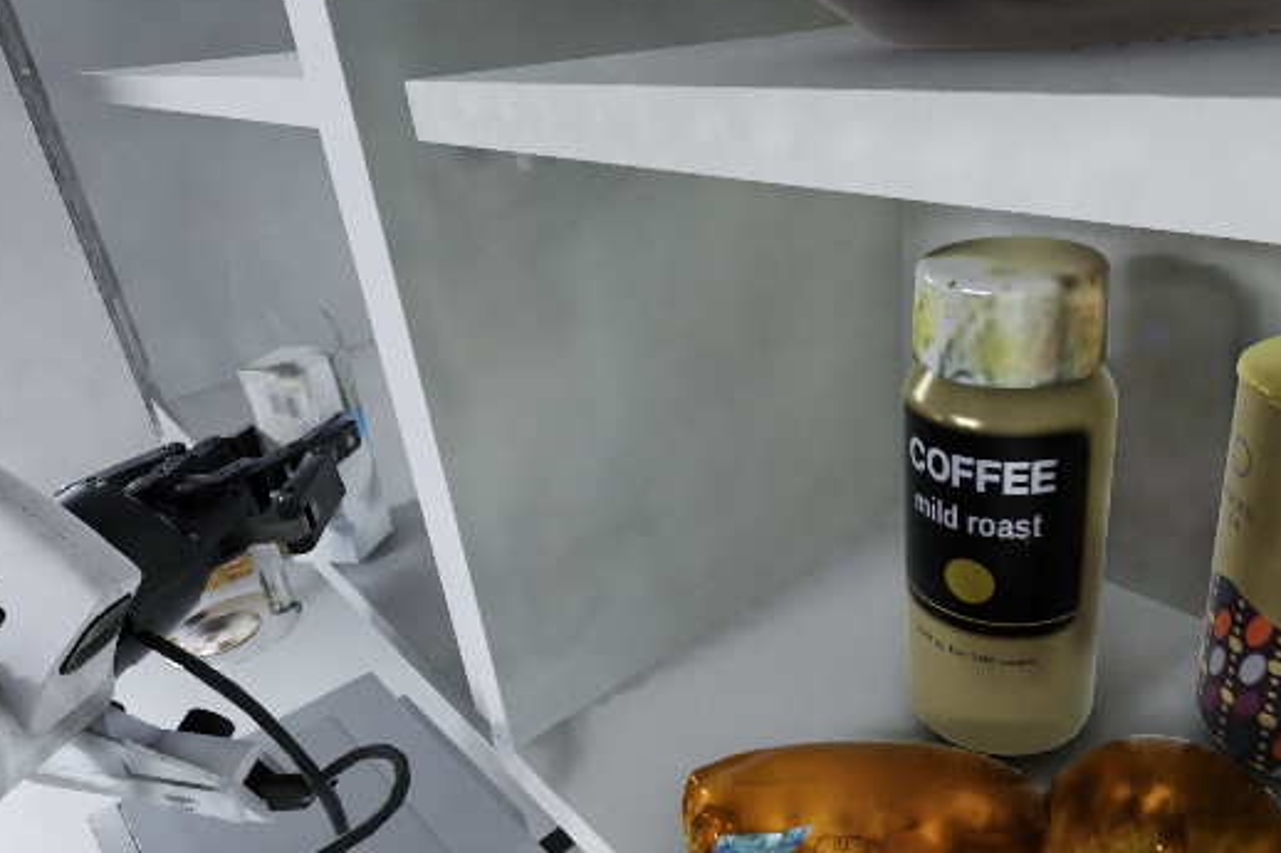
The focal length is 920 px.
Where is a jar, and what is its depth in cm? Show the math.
Location: (983, 678)
Opposite edges: (905, 556), (1104, 561)
Size in pixels = sqrt((1104 - 905)**2 + (561 - 556)**2) = 199 px
Real size ~ 7.2 cm
Depth = focal length * real size / size in pixels = 920 * 7.2 / 199 = 33.3 cm
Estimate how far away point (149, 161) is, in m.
0.73
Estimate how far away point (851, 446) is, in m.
0.49
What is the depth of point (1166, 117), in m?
0.12
